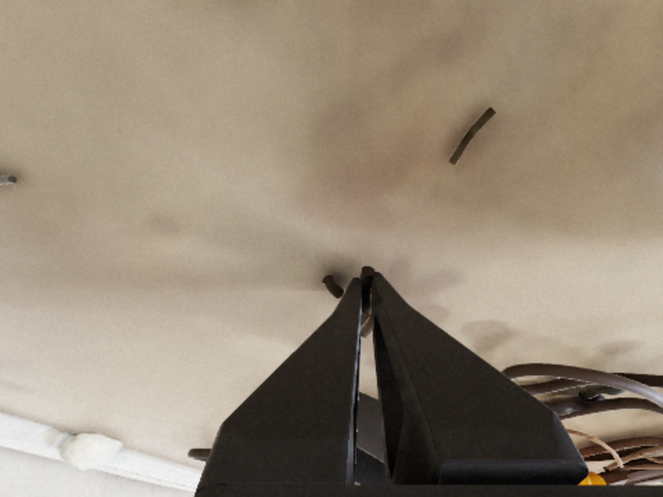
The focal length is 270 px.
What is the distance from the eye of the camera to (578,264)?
0.336 feet

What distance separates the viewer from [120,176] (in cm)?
9.8

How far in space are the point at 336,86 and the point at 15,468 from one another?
37.1 centimetres

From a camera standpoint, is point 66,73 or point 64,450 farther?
point 64,450

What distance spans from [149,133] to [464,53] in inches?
3.63

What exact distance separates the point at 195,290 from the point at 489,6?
0.465 ft

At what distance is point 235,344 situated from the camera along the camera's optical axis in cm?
15.4

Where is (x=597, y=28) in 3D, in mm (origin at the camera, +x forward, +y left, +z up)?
(61, -66, 54)

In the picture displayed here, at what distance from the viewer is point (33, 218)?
11.3 centimetres

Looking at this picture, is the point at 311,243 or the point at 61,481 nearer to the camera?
the point at 311,243

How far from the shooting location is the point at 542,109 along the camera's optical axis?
72mm

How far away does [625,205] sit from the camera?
86 mm

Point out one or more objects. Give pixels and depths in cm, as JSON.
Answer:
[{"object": "insulation scrap", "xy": [463, 141], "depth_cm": 7.7}, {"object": "dark brown cable", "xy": [564, 380], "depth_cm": 15.1}]

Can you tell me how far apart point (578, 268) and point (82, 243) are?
0.659ft

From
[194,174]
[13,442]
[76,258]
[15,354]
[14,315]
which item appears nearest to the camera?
[194,174]

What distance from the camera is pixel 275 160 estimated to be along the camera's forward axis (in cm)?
8.9

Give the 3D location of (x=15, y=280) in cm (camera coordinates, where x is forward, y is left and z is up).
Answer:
(13.5, 13.7, -1.4)

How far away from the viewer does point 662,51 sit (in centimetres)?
6.1
